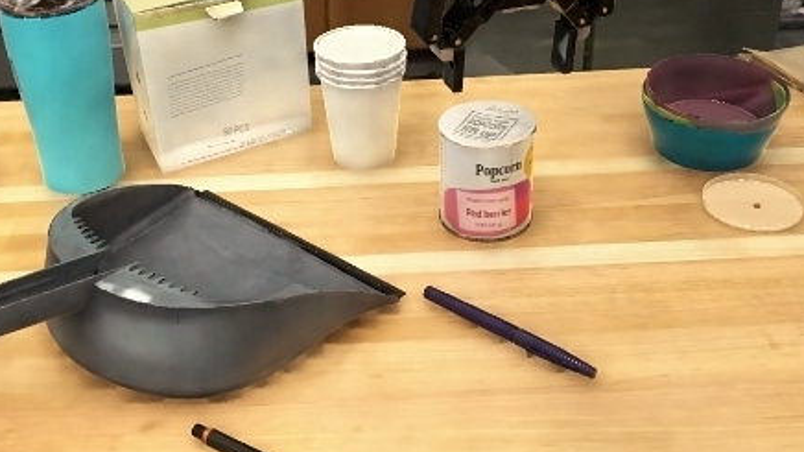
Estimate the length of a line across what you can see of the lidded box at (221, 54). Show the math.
Actual size ≈ 16.5 cm
Edges: (129, 75), (305, 36)
Size in the image = sqrt((305 - 129)^2 + (75 - 36)^2) = 180 px
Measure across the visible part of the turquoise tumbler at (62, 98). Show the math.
Actual size ≈ 7.6 cm
Edges: (24, 104), (114, 90)
Size in the image = sqrt((114 - 24)^2 + (104 - 90)^2) = 91 px
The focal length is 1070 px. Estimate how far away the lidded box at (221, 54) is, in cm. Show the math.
Depth = focal length * actual size / size in the image = 1070 * 16.5 / 180 = 98.1 cm
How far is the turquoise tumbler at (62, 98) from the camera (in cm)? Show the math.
Depth = focal length * actual size / size in the image = 1070 * 7.6 / 91 = 89.4 cm
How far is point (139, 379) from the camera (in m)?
0.70
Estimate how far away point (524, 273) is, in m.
0.81
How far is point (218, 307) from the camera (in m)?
0.68
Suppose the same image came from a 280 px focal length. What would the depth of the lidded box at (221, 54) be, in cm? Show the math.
Depth = focal length * actual size / size in the image = 280 * 16.5 / 180 = 25.7 cm
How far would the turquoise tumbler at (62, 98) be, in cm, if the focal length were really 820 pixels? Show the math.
Depth = focal length * actual size / size in the image = 820 * 7.6 / 91 = 68.5 cm
